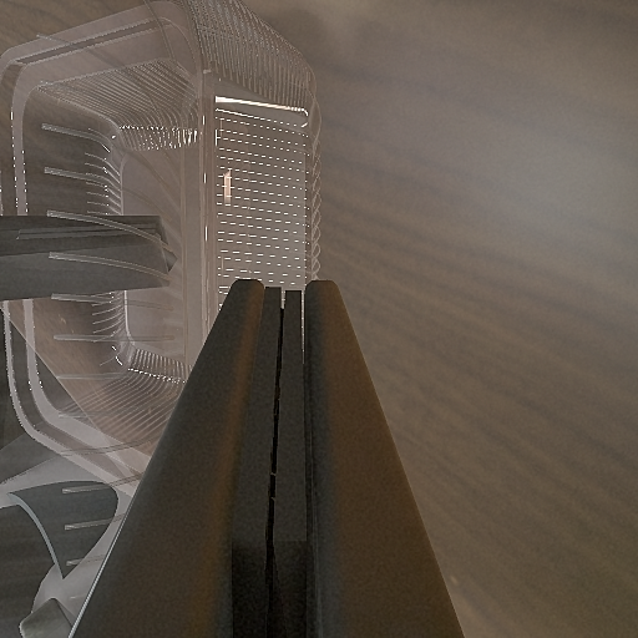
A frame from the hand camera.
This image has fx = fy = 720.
Prompt: Find which of the point at column 614, row 263 and the point at column 308, row 363 lies farther from the camera.
Response: the point at column 614, row 263

Prompt: What's the camera-distance offset of the point at column 452, row 338 beyond the point at column 285, row 359? [mm]
Response: 123mm

Prompt: Camera-to-point at column 481, row 596 range? [mm]
Response: 193mm

Prompt: depth of the point at column 525, row 527
[mm]
Response: 181mm

